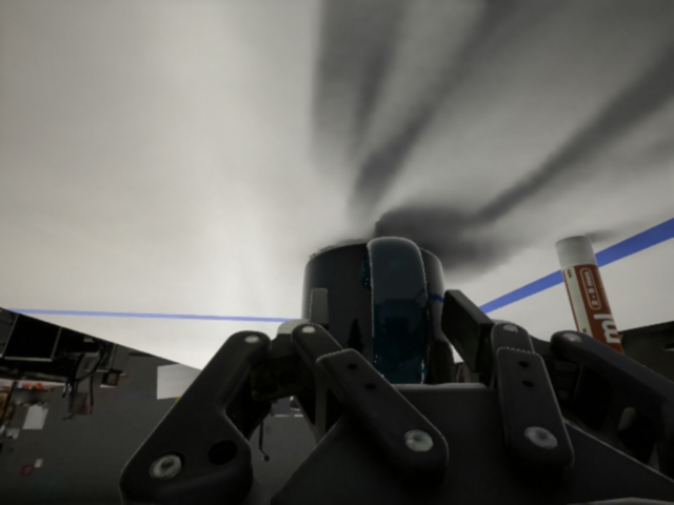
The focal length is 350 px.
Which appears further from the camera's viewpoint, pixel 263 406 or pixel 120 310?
pixel 120 310

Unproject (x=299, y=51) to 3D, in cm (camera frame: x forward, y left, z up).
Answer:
(9.3, 1.0, 5.4)

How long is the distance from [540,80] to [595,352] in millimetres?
85

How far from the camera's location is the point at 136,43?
0.091 m

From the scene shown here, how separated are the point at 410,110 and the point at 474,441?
0.095 meters

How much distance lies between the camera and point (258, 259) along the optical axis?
23.4 cm

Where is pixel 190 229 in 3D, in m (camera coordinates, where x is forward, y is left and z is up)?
(0.193, 0.082, 0.013)

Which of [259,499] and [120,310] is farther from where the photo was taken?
[120,310]

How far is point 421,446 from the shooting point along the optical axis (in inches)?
2.65

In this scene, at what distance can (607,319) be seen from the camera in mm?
178

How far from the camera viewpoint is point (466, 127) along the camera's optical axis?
0.119 meters

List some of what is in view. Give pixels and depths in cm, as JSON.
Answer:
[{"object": "marker", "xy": [579, 247], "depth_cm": 19.4}]

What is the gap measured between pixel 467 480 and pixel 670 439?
2.01 inches

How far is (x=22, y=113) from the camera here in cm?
11.4

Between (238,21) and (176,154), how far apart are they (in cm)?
6.3

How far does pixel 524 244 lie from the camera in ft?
0.686

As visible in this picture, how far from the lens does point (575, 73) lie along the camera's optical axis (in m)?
0.098

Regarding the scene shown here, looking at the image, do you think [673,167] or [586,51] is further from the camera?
[673,167]
